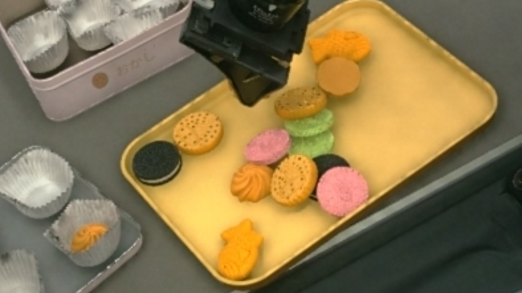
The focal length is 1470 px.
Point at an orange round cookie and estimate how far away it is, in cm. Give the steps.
Position in the image: (301, 173)
Opposite edges: (281, 205), (305, 156)
Apparent size = √((305 − 281)² + (205 − 156)²) = 55 px
Actual size ≈ 4.8 cm
Distance from the camera = focal length × actual size / apparent size = 1470 × 4.8 / 55 = 128.3 cm
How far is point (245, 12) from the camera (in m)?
1.216
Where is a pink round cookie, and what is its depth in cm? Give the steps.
Position in the image: (269, 147)
Opposite edges: (246, 158), (289, 136)
Apparent size = √((289 − 246)² + (158 − 136)²) = 48 px
Actual size ≈ 4.5 cm
Distance from the camera = focal length × actual size / apparent size = 1470 × 4.5 / 48 = 137.8 cm
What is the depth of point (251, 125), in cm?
138.5
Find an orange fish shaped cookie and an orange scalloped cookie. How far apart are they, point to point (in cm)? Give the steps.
Orange fish shaped cookie: pixel (239, 267), depth ≈ 125.1 cm
Orange scalloped cookie: pixel (251, 178), depth ≈ 131.7 cm
Difference across the image ≈ 7.3 cm
Depth difference = 131.7 − 125.1 = 6.6 cm
Straight-line distance = √(difference across the image² + depth difference²) = √(7.3² + 6.6²) = 9.8 cm
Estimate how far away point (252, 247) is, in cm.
126.2
